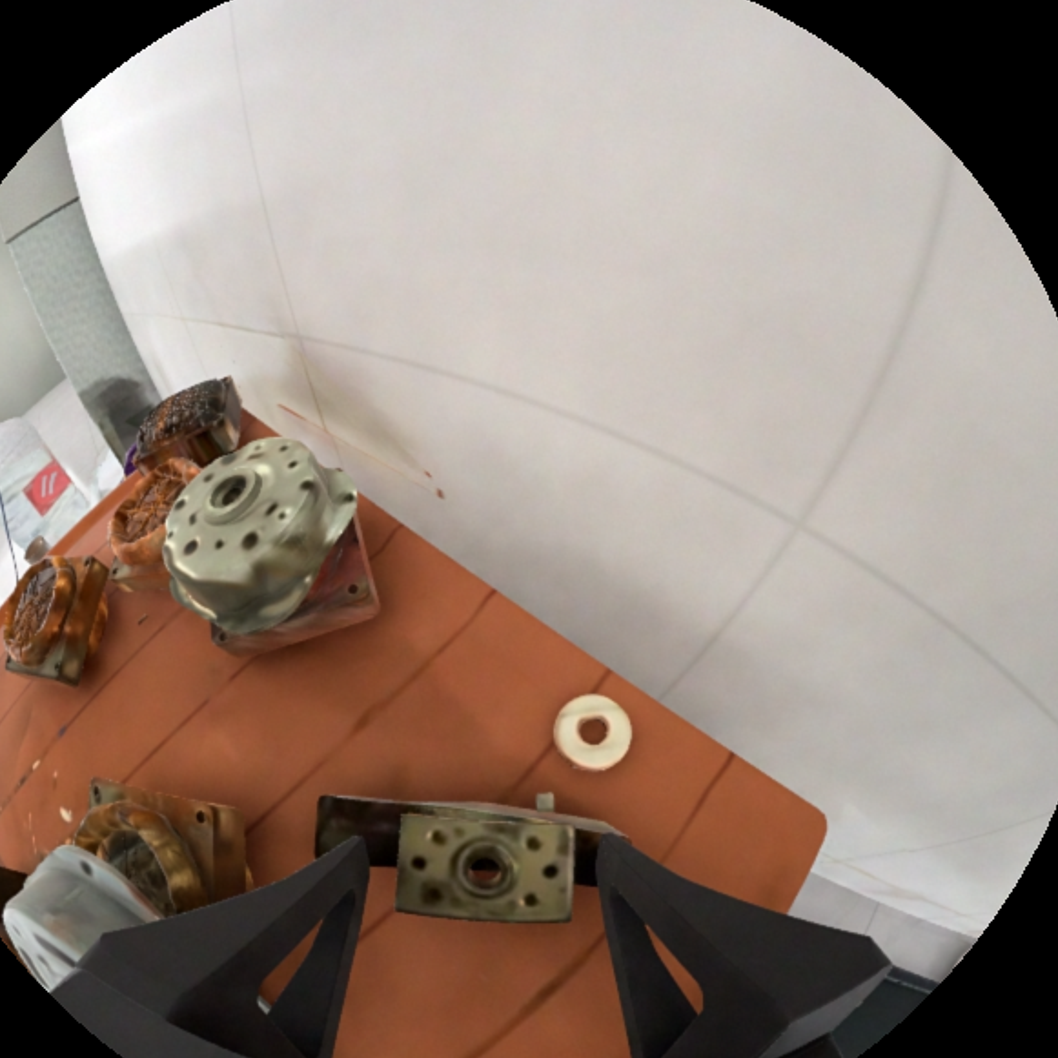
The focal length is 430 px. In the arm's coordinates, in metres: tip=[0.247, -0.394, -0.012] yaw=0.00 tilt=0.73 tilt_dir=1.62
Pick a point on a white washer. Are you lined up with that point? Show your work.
White washer: at (570, 716)
Where the gripper would land if lowered straight down: (482, 857)
Offset right in the image ≈ 0.032 m
Offset up in the image ≈ 0.051 m
Image right, in the arm's axes = (cos(yaw), sin(yaw)) = (cos(0.00), sin(0.00)) = (1.000, 0.000)
Image up, in the arm's axes = (-sin(yaw), cos(yaw)) = (0.000, 1.000)
Move = offset right * image right + offset up * image up = 0.032 * (1.000, 0.000) + 0.051 * (0.000, 1.000) = (0.032, 0.051) m
New position = tip + move = (0.247, -0.394) + (0.032, 0.051) = (0.279, -0.343) m
Length of the move = sqrt(0.032^2 + 0.051^2) = 0.060 m
Lined up (within 0.02 m)? 0.060 >= 0.02, so no
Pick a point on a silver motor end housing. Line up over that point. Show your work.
Silver motor end housing: at (248, 585)
Where the gripper would land if lowered straight down: (482, 857)
Offset right in the image ≈ -0.083 m
Offset up in the image ≈ 0.081 m
Image right, in the arm's axes = (cos(yaw), sin(yaw)) = (cos(0.00), sin(0.00)) = (1.000, 0.000)
Image up, in the arm's axes = (-sin(yaw), cos(yaw)) = (0.000, 1.000)
Move = offset right * image right + offset up * image up = -0.083 * (1.000, 0.000) + 0.081 * (0.000, 1.000) = (-0.083, 0.081) m
New position = tip + move = (0.247, -0.394) + (-0.083, 0.081) = (0.164, -0.313) m
Length of the move = sqrt((-0.083)^2 + 0.081^2) = 0.116 m
Lined up to begin with (within 0.02 m)? 0.116 >= 0.02, so no
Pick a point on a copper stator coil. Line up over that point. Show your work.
Copper stator coil: at (68, 614)
Where the gripper would land if lowered straight down: (482, 857)
Offset right in the image ≈ -0.232 m
Offset up in the image ≈ 0.075 m
Image right, in the arm's axes = (cos(yaw), sin(yaw)) = (cos(0.00), sin(0.00)) = (1.000, 0.000)
Image up, in the arm's axes = (-sin(yaw), cos(yaw)) = (0.000, 1.000)
Move = offset right * image right + offset up * image up = -0.232 * (1.000, 0.000) + 0.075 * (0.000, 1.000) = (-0.232, 0.075) m
New position = tip + move = (0.247, -0.394) + (-0.232, 0.075) = (0.015, -0.319) m
Length of the move = sqrt((-0.232)^2 + 0.075^2) = 0.244 m
Lined up to begin with (within 0.02 m)? 0.244 >= 0.02, so no
